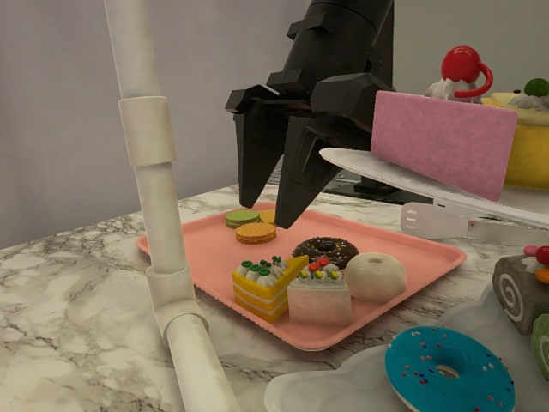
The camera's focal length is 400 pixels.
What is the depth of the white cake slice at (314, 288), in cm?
29.7
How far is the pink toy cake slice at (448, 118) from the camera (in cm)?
13.4
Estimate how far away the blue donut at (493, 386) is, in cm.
21.5
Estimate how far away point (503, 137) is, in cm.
11.9
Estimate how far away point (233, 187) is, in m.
0.766
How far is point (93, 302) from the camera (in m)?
0.364
